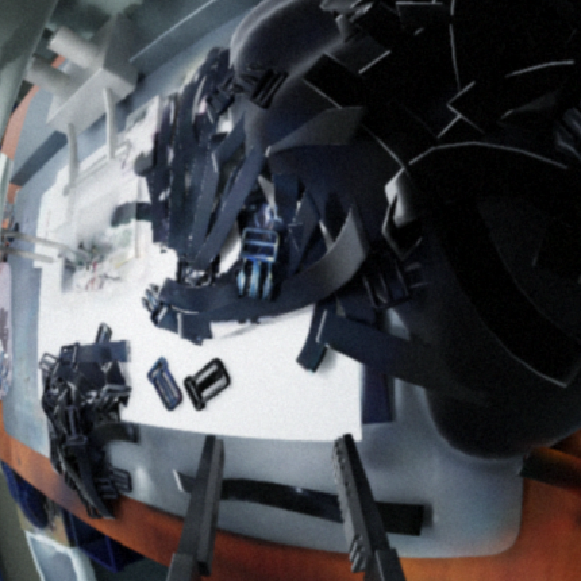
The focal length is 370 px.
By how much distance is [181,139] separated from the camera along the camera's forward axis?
0.32 meters

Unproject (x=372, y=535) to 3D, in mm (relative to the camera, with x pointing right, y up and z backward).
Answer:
(25, -74, -92)

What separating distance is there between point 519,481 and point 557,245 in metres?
0.14

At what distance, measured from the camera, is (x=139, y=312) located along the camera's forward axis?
1.051 ft

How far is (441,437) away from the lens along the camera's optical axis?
0.606ft

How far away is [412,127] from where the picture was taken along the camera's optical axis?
134mm

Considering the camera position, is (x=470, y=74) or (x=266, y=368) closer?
(x=470, y=74)

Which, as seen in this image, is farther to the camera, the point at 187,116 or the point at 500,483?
the point at 187,116

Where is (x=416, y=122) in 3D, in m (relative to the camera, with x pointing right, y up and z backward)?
(0.053, 0.067, -0.132)

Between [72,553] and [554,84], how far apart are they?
1234 mm

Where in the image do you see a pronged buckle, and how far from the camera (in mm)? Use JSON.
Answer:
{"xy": [241, 281], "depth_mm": 240}

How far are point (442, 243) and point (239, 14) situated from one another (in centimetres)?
36.2

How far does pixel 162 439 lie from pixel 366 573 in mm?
245

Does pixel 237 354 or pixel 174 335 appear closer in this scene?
pixel 237 354

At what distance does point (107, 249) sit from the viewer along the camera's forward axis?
0.35 m

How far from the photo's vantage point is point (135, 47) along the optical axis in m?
0.35

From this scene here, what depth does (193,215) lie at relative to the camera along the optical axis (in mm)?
294

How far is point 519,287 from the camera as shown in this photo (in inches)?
4.54

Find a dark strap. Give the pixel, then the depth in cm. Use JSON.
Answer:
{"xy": [337, 276], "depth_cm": 18.7}
